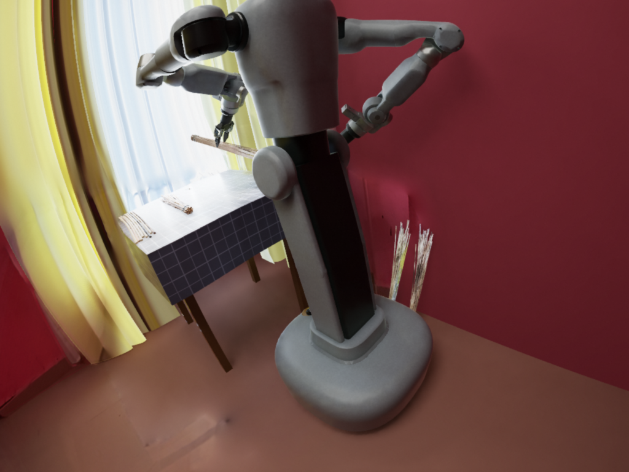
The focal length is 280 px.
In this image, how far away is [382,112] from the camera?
0.851 meters

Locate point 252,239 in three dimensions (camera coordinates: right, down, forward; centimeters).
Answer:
(-22.8, 1.5, 103.2)

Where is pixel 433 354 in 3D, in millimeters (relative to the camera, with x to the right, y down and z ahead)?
(536, 530, 1120)

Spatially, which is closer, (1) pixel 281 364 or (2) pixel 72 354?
(1) pixel 281 364

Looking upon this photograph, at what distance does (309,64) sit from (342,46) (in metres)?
0.248

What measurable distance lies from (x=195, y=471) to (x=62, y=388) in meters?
1.136

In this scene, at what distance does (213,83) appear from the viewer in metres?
0.855

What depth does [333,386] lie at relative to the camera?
32.07 inches

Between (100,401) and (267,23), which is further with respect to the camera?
(100,401)

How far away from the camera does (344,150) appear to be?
0.786 m

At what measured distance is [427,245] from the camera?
1137mm

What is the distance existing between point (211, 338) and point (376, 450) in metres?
0.807

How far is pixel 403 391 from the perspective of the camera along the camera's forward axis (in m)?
0.789

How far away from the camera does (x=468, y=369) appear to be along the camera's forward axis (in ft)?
3.275

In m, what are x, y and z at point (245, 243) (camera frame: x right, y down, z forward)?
(-0.251, 0.026, 1.010)

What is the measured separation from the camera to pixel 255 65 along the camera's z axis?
0.558m

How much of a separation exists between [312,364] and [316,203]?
1.809 feet

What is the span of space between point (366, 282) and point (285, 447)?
2.283 feet

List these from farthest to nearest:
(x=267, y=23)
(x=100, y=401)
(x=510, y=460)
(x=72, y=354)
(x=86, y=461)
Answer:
(x=72, y=354)
(x=100, y=401)
(x=86, y=461)
(x=510, y=460)
(x=267, y=23)

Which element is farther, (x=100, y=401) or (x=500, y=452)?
(x=100, y=401)

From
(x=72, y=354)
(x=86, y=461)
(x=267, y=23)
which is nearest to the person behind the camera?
(x=267, y=23)

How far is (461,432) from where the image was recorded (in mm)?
766

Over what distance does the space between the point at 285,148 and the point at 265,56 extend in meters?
0.247
